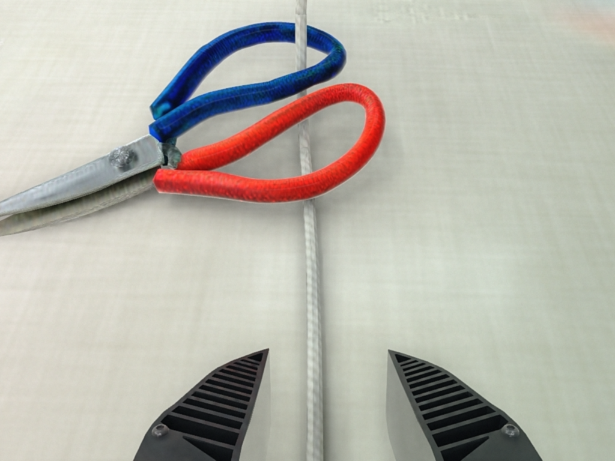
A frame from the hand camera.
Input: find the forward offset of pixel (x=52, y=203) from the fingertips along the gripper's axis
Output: 8.4 cm
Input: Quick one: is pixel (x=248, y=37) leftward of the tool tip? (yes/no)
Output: yes
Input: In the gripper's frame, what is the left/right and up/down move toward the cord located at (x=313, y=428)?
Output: left by 0.4 cm; down by 2.1 cm
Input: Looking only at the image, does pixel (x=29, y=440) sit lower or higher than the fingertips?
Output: lower
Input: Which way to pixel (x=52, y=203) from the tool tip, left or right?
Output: left
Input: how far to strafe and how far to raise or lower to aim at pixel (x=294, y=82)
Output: left by 1.3 cm; up by 9.4 cm
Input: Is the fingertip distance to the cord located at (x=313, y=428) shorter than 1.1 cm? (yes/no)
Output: no
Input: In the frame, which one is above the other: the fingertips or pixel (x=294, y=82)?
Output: pixel (x=294, y=82)
